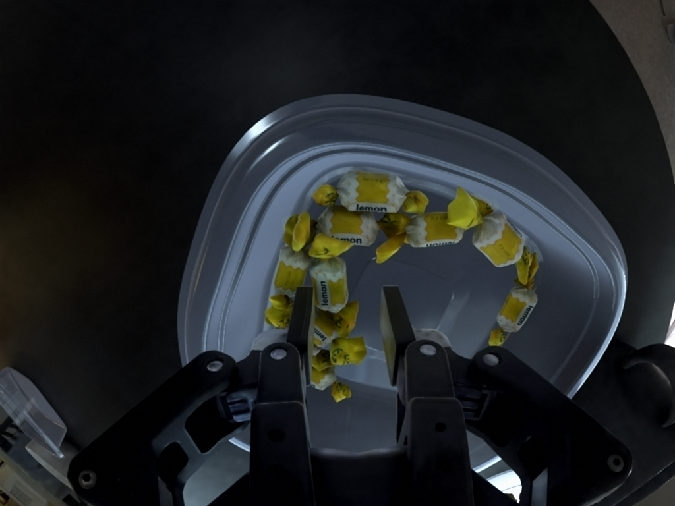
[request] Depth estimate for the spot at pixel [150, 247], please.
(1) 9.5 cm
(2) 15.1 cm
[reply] 2
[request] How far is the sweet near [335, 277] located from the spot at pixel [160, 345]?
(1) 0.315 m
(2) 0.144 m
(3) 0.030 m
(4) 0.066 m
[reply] 2
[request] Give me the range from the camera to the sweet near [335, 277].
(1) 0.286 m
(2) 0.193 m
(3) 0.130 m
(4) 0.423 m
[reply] 3
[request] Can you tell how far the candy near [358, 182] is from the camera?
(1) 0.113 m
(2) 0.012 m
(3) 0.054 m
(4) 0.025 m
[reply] 1
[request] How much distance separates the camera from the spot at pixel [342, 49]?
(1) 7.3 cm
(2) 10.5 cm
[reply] 2
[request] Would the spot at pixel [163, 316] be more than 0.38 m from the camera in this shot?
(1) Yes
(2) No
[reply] 2
